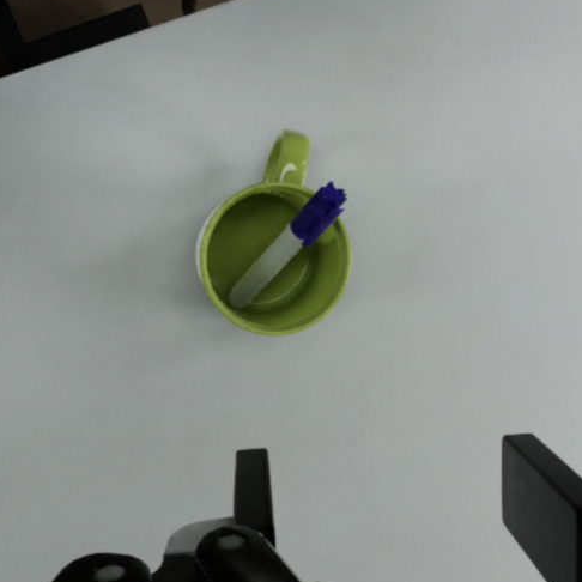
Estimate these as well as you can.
Depth estimate for the whiteboard marker located at (246,290), please. Answer in centimetres. Reply in plain English.
=> About 45.3 cm from the camera.
Is the spot at pixel (173,363) less than 20 cm out from the lens?
=> Nope.
I need to know if the spot at pixel (367,83) is closer than 120 cm to the camera.
=> Yep.
Along the viewing direction, how far away is the spot at pixel (95,283) in centimetres? Reply in plain English.
=> Its depth is about 47.1 cm.
What's the range from the camera to the spot at pixel (508,94) in centimetres? Reply in plain English.
=> It's 50.8 cm away.
How far apart are the whiteboard marker located at (246,290) and the spot at pixel (7,347) in real space, point to point in centimetres? Reply in plain English.
=> ~16.2 cm
